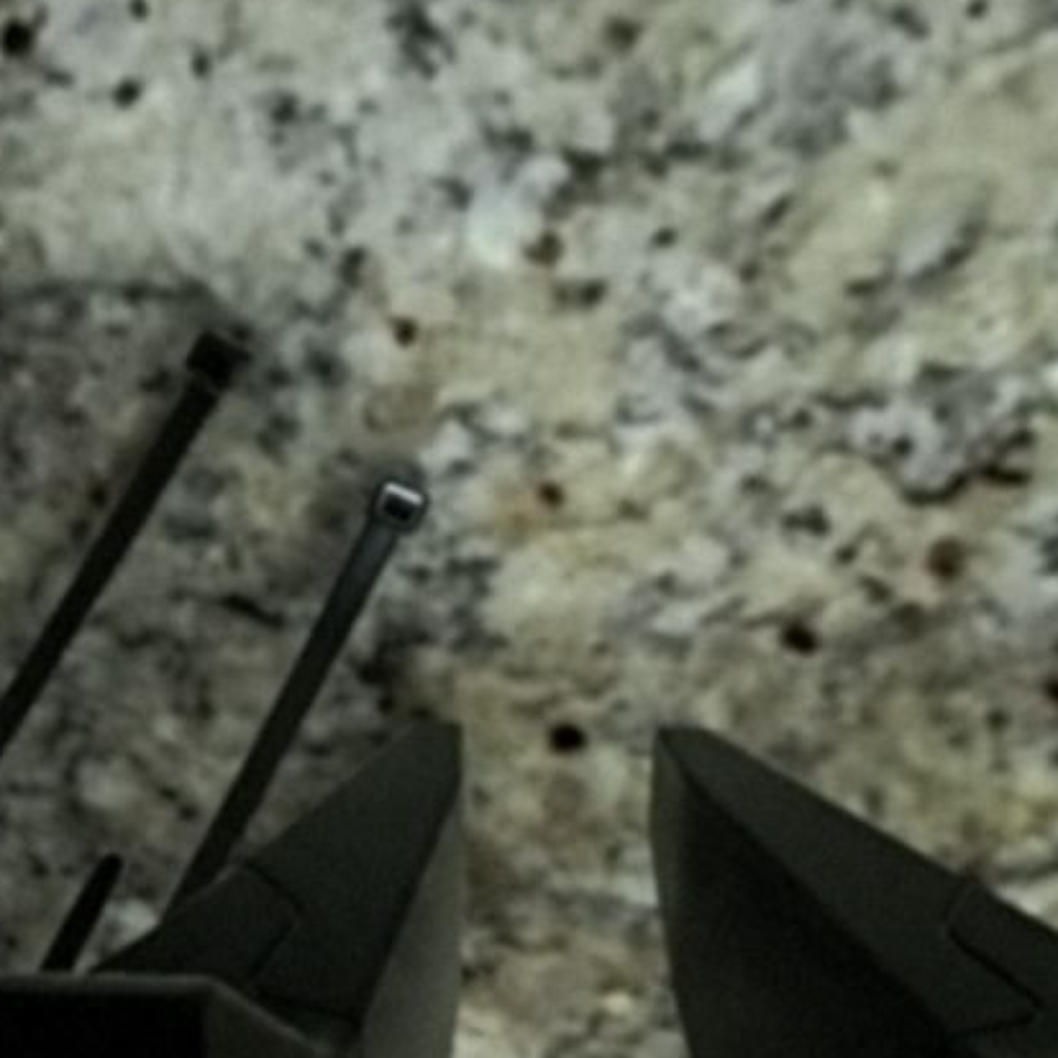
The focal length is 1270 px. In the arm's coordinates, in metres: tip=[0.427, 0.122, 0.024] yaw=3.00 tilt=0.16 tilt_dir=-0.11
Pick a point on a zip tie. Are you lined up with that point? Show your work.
Zip tie: at (380, 503)
Where the gripper would land: (594, 563)
Error right in the image ≈ -0.027 m
Error up in the image ≈ 0.008 m
Image right, in the arm's axes = (cos(yaw), sin(yaw)) = (cos(3.00), sin(3.00)) = (-0.990, 0.141)
Image up, in the arm's axes = (-sin(yaw), cos(yaw)) = (-0.141, -0.990)
Move = error right · image right + error up · image up = -0.027 · (-0.990, 0.141) + 0.008 · (-0.141, -0.990) = (0.026, -0.012) m
New position = tip + move = (0.427, 0.122) + (0.026, -0.012) = (0.453, 0.110) m
Length of the move = √(0.026² + (-0.012)²) = 0.029 m
Lined up (within 0.02 m)? 0.029 ≥ 0.02, so no
